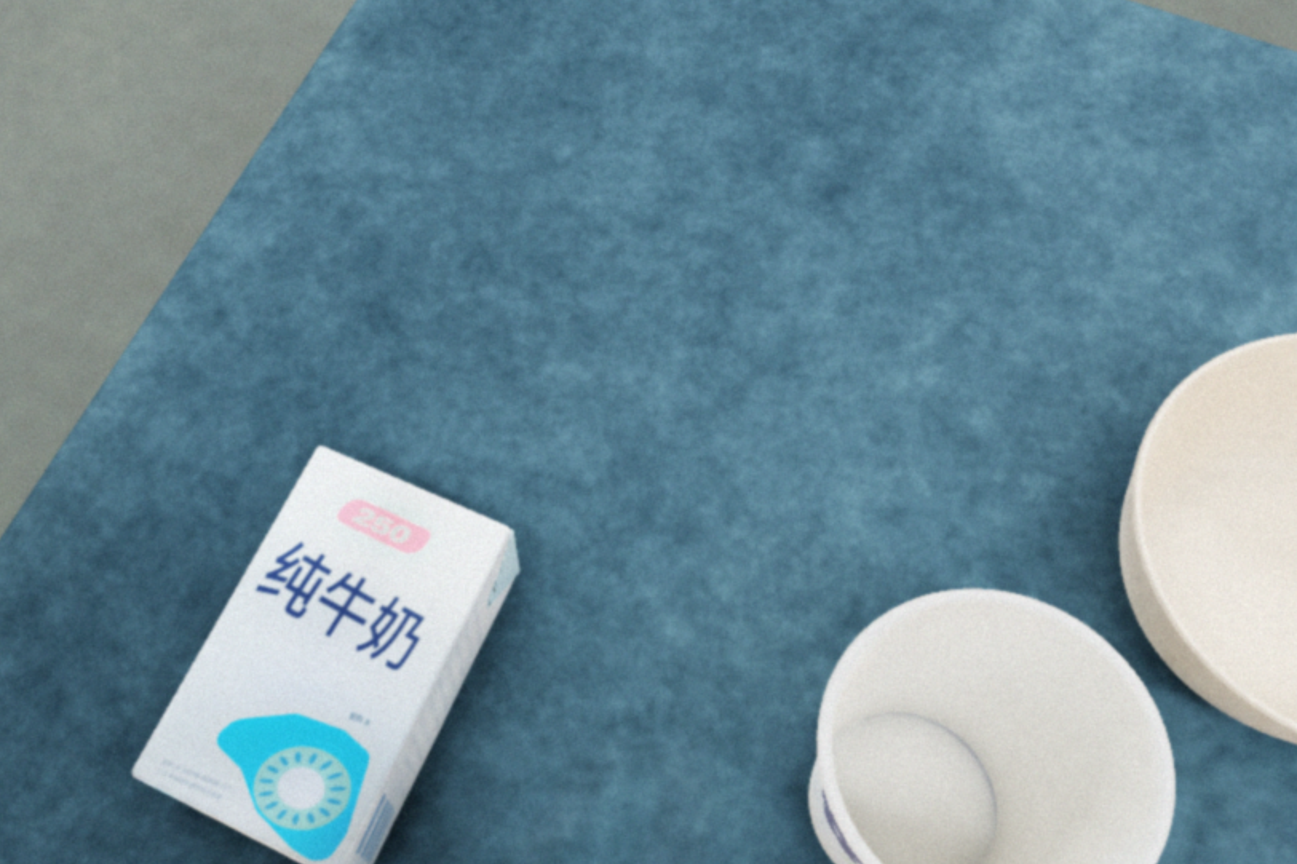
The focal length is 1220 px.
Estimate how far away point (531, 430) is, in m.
0.405
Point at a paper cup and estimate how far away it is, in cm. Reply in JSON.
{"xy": [940, 767], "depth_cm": 35.3}
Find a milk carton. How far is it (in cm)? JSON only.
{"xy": [291, 665], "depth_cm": 33.6}
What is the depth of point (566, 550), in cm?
38.9
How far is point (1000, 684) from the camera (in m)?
0.321
